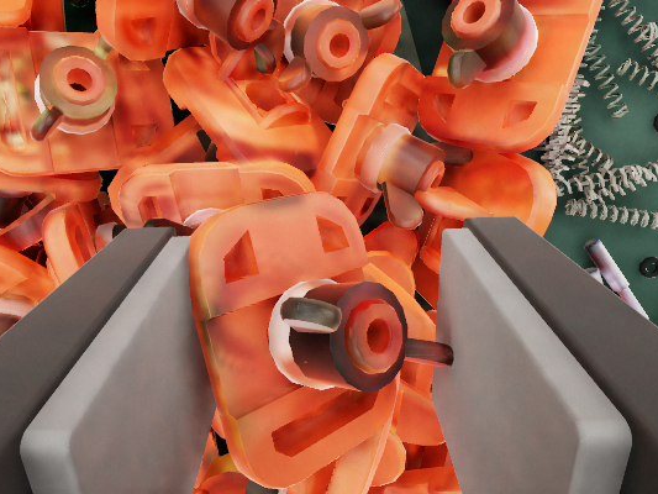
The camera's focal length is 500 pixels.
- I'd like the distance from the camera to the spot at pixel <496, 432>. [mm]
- about 45 mm
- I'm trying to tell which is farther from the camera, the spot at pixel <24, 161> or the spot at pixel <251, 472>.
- the spot at pixel <24, 161>
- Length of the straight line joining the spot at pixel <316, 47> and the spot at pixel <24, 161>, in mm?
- about 58 mm
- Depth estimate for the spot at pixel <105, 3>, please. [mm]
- about 75 mm
